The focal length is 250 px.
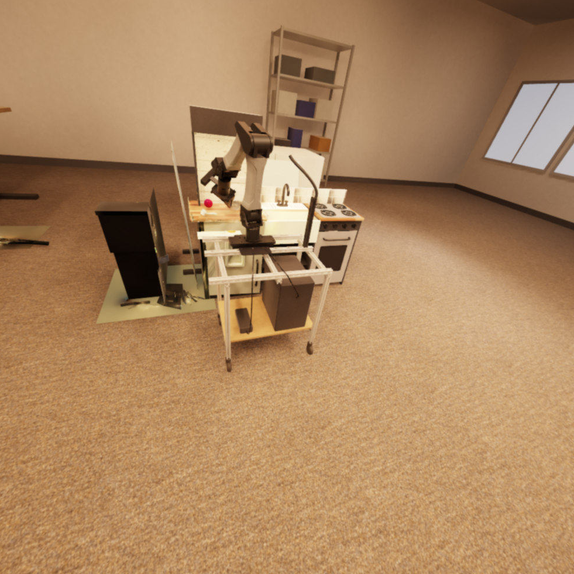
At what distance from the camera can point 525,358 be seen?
4.789ft

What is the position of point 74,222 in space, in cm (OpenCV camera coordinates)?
(-183.3, -56.1, 214.6)

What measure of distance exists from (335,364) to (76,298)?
58.91 inches

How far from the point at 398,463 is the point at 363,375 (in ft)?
1.246

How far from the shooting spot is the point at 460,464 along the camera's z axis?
94.4 cm

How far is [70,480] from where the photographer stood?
30.44 inches

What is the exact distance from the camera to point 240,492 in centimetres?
79.9

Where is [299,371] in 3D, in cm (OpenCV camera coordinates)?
(6.2, 41.2, 119.9)

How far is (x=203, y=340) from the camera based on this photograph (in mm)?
1279

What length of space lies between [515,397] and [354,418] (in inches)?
35.04

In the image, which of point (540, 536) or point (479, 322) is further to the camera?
point (479, 322)

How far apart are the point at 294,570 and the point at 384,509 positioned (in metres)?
0.332

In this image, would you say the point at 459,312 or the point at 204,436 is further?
the point at 459,312

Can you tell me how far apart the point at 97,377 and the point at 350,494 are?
3.586 feet

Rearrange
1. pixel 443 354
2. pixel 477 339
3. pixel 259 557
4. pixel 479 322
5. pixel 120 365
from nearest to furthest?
pixel 259 557, pixel 120 365, pixel 443 354, pixel 477 339, pixel 479 322

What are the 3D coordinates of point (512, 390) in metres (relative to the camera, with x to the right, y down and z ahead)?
(1.168, 0.536, 1.260)

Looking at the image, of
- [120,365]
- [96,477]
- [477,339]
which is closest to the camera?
[96,477]

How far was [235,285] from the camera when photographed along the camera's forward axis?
153.5cm

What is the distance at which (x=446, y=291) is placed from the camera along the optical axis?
1.972 m

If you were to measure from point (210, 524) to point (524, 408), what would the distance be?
146.1 centimetres

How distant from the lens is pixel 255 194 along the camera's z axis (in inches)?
37.49

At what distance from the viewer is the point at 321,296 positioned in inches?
42.45

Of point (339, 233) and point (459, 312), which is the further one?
point (459, 312)
